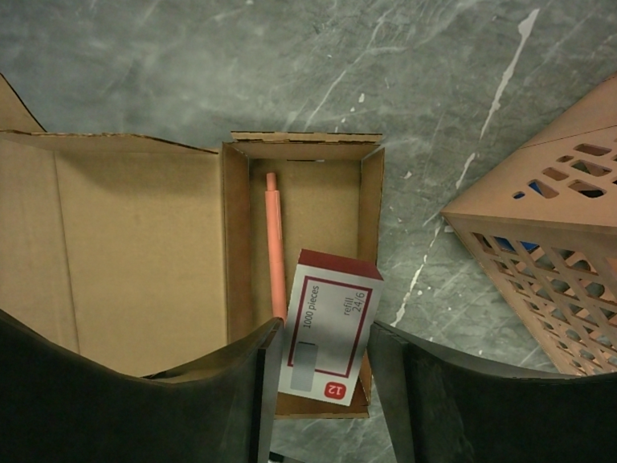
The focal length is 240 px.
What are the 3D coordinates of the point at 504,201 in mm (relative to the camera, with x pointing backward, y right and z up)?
(-148, 121, 19)

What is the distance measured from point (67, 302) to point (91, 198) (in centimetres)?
6.5

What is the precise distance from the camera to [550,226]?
112mm

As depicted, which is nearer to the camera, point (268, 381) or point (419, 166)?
point (268, 381)

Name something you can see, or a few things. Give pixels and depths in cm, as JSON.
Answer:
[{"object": "orange file organizer rack", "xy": [473, 208], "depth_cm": 16.7}, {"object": "thin salmon-pink stick", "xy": [271, 198], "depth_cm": 18.5}]

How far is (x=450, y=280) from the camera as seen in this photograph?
0.691ft

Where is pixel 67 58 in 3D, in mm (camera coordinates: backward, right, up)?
(-183, -183, 131)

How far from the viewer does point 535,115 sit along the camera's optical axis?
0.194m

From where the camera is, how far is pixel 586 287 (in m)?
0.213

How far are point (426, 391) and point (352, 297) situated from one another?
4.4cm

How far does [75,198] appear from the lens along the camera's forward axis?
0.455 ft

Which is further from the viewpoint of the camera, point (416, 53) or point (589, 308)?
point (416, 53)

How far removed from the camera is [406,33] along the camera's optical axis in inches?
7.27

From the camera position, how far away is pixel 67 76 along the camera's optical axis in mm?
185

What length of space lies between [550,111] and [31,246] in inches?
14.67

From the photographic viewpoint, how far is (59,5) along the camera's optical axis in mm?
179

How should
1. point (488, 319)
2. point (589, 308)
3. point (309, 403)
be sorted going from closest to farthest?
point (589, 308) → point (309, 403) → point (488, 319)

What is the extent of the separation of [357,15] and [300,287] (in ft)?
0.678
